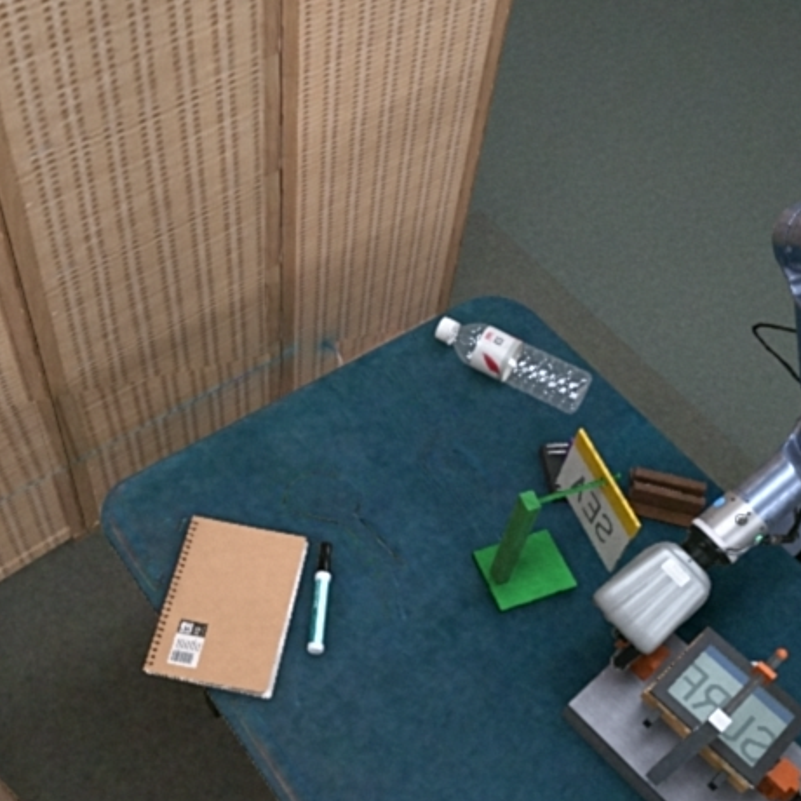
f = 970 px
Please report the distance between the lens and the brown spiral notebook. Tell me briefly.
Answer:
1140 millimetres from the camera.
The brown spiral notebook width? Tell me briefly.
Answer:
I'd put it at 150 millimetres.
